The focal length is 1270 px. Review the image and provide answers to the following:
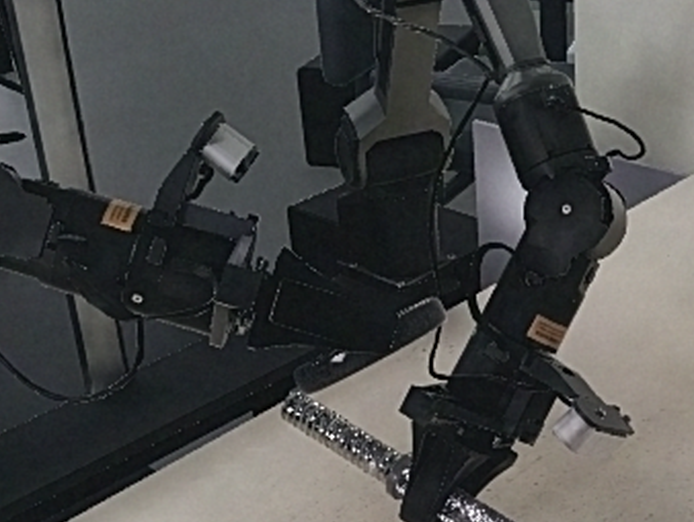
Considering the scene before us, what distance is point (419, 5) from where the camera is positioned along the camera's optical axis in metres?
1.03

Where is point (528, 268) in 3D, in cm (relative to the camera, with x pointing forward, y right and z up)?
(83.2, 12.0, -0.5)

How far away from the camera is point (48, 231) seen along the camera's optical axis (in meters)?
0.68

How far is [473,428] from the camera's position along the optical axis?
2.822 ft

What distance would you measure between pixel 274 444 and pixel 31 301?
0.39 metres

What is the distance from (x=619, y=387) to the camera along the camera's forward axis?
108.3 cm

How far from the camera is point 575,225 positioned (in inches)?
32.21

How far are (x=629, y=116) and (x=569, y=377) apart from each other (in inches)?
31.89

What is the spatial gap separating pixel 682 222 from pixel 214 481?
629 mm

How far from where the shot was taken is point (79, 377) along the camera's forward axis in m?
1.17

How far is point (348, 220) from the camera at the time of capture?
4.015 ft

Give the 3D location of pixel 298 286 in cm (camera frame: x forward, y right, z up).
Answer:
(65.9, -2.5, -1.3)

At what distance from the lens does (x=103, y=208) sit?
27.18 inches

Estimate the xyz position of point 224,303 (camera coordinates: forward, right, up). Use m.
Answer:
(0.628, -0.060, -0.021)

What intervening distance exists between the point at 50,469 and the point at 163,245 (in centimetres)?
38.3

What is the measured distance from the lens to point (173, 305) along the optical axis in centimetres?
68.7

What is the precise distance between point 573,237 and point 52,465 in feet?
1.48
